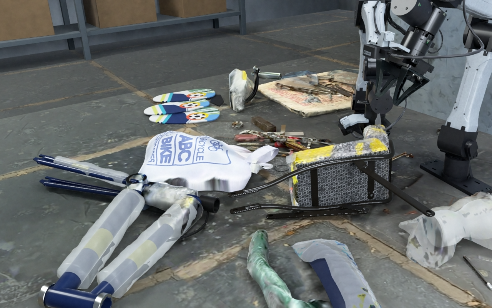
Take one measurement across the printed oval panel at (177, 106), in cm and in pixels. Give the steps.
Real span ≈ 26.3 cm
Opposite edges: (143, 111), (209, 103)
Apparent span = √((209 - 143)² + (111 - 103)²) = 66 px
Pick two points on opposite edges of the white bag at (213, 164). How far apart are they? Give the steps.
Real span ≈ 31.5 cm
Opposite edges: (145, 154), (258, 172)
Apparent span = √((258 - 145)² + (172 - 154)²) = 114 px
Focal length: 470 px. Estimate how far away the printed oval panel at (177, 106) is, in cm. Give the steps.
Depth = focal length × real span / apparent span = 470 × 26.3 / 66 = 187.3 cm
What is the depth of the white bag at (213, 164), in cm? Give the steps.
Depth = focal length × real span / apparent span = 470 × 31.5 / 114 = 129.9 cm
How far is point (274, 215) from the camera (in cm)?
111.8
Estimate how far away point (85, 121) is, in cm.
181.1
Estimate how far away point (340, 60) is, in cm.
252.3
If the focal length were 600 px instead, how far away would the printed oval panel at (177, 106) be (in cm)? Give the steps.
Depth = focal length × real span / apparent span = 600 × 26.3 / 66 = 239.1 cm
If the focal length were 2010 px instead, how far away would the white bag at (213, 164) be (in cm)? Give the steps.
Depth = focal length × real span / apparent span = 2010 × 31.5 / 114 = 555.4 cm
